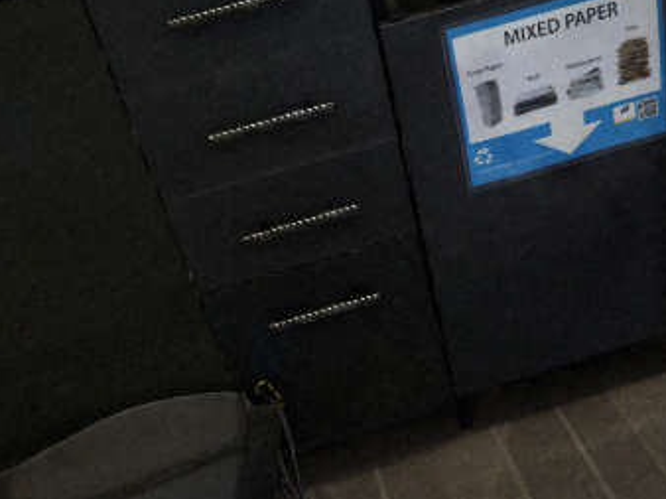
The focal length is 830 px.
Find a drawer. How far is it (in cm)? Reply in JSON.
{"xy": [314, 348], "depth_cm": 118.2}
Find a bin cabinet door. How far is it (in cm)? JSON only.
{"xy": [617, 208], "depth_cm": 117.3}
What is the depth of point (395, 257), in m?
1.139
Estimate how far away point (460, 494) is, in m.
1.231
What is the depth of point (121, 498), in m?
1.060
